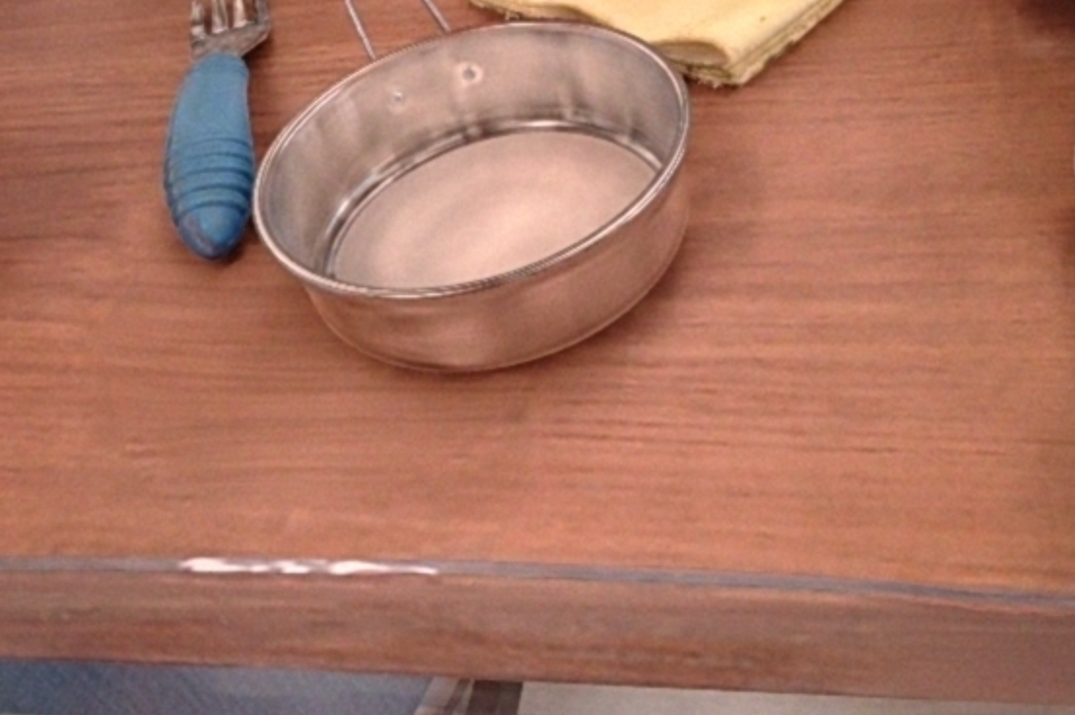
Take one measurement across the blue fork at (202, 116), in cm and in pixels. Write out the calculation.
Real span ≈ 2.0 cm
Endpoints: (171, 113), (248, 121)
Span in pixels = √((248 - 171)² + (121 - 113)²) = 77 px
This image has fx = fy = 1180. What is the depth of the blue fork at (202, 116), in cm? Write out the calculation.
Distance from the camera = focal length × real span / span in pixels = 1180 × 2.0 / 77 = 30.6 cm
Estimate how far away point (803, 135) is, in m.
0.285
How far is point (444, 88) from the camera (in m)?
0.298
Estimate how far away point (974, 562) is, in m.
0.197
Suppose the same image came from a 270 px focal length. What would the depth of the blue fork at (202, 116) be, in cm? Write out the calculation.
Distance from the camera = focal length × real span / span in pixels = 270 × 2.0 / 77 = 7.0 cm
